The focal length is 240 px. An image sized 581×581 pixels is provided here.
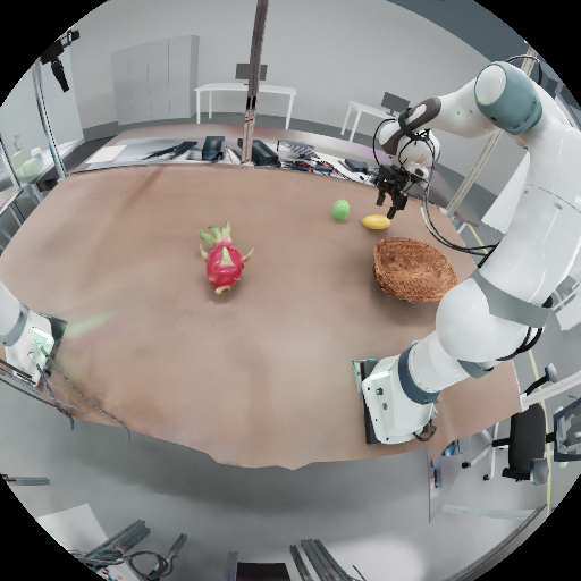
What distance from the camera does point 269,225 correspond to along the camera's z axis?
2.637ft

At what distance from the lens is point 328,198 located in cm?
96.9

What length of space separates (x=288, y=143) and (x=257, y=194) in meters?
0.511

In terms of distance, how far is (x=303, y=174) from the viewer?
3.492ft

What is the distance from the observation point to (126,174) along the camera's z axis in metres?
0.911

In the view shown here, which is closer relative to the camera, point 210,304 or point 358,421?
point 358,421

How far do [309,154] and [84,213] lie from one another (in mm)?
1126

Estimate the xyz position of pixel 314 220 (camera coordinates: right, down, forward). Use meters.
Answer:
(0.091, -0.262, 0.858)

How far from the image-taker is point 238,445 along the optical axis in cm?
41.7

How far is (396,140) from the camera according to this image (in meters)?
0.467

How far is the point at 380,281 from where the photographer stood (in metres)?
0.666

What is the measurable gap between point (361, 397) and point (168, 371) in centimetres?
46.1

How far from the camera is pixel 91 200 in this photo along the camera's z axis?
0.773 m

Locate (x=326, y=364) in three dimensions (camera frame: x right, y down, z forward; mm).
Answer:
(87, 181, 554)

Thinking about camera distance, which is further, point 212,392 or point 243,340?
point 243,340

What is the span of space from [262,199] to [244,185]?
0.421 ft

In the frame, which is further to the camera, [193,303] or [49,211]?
[49,211]
